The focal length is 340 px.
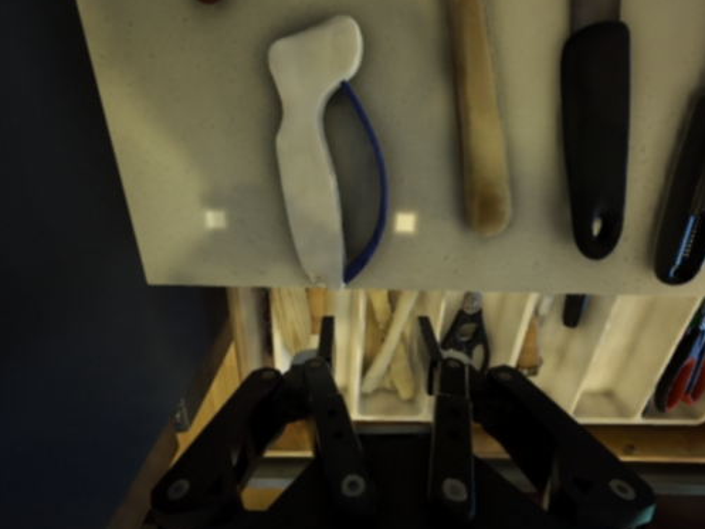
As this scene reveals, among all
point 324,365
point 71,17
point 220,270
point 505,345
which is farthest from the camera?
point 505,345

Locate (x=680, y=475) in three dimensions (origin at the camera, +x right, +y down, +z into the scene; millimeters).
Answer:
(392, 253, 409)

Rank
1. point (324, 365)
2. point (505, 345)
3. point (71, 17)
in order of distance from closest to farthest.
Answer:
1. point (324, 365)
2. point (71, 17)
3. point (505, 345)

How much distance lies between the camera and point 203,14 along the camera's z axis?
170 millimetres

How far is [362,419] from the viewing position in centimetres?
44.4

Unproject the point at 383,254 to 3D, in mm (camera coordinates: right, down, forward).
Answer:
(21, -7, 226)

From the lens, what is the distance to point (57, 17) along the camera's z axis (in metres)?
0.157

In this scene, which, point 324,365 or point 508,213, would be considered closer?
point 324,365

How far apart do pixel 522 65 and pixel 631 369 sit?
1.505ft

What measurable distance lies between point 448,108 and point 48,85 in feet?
0.638

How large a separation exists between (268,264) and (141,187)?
0.291 feet

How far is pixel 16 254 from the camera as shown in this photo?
13.9 centimetres

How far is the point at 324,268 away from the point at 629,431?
498 millimetres

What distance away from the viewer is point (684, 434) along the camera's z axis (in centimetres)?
44.7

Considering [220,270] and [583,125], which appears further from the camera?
[220,270]

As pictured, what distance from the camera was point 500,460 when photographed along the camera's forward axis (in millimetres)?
418

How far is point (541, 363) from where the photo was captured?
1.402 feet

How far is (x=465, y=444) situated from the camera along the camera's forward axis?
102 millimetres

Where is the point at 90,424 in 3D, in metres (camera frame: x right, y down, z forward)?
(-0.141, 0.086, 0.182)

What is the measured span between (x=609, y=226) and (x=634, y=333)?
34.5 centimetres

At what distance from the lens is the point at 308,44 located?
0.162 m

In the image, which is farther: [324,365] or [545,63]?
[545,63]

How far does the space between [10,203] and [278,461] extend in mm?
379
